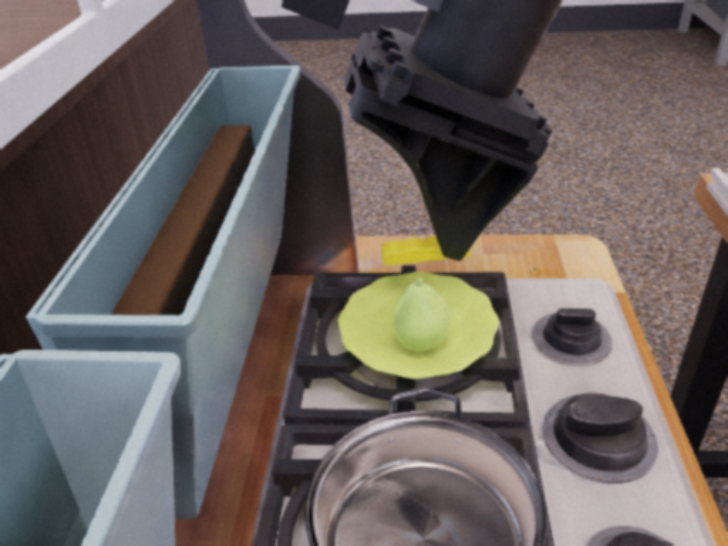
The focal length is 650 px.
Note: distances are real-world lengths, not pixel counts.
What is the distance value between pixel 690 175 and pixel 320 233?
1495 millimetres

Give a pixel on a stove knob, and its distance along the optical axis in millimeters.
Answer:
(620, 435), 337 millimeters

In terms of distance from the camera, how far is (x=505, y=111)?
0.308 m

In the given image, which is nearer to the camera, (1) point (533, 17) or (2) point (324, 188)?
(1) point (533, 17)

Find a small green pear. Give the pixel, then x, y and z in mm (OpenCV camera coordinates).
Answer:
(420, 326), at (31, 29, 360)

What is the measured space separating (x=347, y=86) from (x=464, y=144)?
7.1 cm

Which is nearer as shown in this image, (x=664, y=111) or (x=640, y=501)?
(x=640, y=501)

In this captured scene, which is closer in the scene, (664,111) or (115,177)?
(115,177)

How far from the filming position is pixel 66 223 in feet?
1.643

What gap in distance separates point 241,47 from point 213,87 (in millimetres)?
34

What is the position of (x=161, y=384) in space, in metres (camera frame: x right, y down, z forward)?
(-0.058, 0.032, 0.186)

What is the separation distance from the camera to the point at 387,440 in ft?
1.019

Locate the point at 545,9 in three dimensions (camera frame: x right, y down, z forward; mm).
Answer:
(82, -119, 295)

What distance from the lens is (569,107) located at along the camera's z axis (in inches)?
81.53

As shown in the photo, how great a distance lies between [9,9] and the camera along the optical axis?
639 mm

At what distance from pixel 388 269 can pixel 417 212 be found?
1.105 m

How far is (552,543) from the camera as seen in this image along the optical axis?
294 mm

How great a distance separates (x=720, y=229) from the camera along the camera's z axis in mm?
569

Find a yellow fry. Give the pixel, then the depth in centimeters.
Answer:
[393,250], 38.7 centimeters

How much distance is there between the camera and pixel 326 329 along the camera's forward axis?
41.5 cm
